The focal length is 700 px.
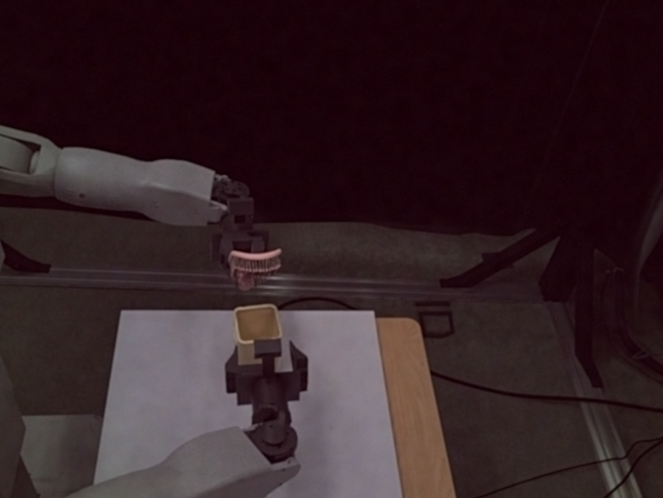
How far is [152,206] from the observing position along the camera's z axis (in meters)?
1.295

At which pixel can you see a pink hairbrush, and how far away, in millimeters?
(257, 262), 1020 millimeters

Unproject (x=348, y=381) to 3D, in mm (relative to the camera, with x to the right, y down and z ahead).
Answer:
(32, 247, 1311)

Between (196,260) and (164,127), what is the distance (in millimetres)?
449

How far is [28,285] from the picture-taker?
2.187 metres

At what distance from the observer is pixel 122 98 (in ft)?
6.903

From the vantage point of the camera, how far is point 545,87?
2146mm

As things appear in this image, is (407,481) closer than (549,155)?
Yes

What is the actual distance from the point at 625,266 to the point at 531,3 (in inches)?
39.99

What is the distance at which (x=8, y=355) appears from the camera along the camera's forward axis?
200.6 centimetres

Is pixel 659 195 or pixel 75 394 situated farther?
pixel 659 195

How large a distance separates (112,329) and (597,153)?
165.7 cm

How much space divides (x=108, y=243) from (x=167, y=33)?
0.757 meters

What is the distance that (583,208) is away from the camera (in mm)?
2076

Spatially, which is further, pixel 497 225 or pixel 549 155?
pixel 497 225

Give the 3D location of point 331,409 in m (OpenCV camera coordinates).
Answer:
(0.000, 0.288, 1.266)

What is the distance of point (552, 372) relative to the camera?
7.083ft

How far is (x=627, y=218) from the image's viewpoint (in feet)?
7.927
